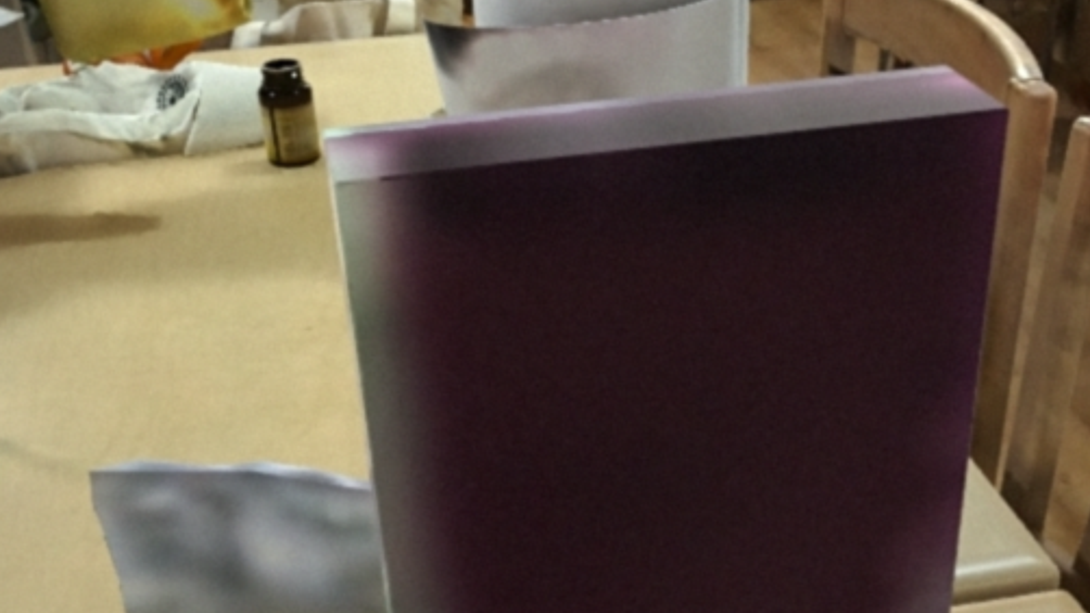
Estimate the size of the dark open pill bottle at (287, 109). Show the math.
Actual size ≈ 9.4 cm
Edge pixels: (279, 59), (297, 166)
Size in the image = sqrt((297 - 279)^2 + (166 - 59)^2) = 109 px
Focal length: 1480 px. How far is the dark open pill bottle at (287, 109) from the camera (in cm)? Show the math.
Depth = focal length * actual size / size in the image = 1480 * 9.4 / 109 = 127.6 cm
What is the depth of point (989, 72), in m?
1.237
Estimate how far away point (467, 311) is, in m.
0.436
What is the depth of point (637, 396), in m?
0.465
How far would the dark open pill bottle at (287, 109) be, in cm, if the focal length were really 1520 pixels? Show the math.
Depth = focal length * actual size / size in the image = 1520 * 9.4 / 109 = 131.1 cm
